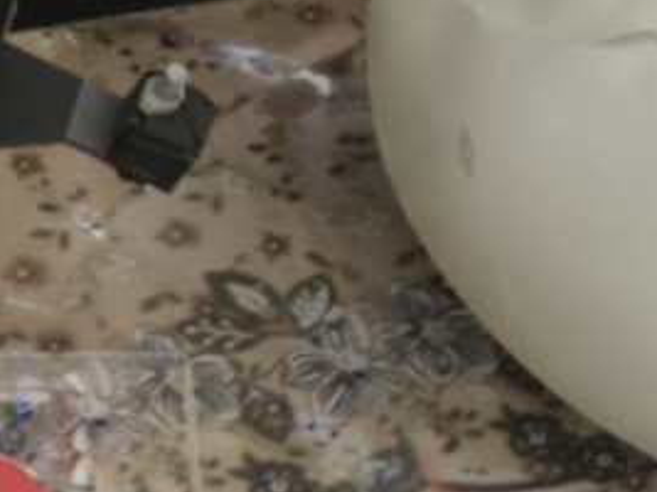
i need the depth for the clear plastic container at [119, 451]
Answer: 2.18 metres
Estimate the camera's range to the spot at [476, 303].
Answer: 2.15 metres
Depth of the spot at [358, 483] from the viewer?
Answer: 2.18 metres
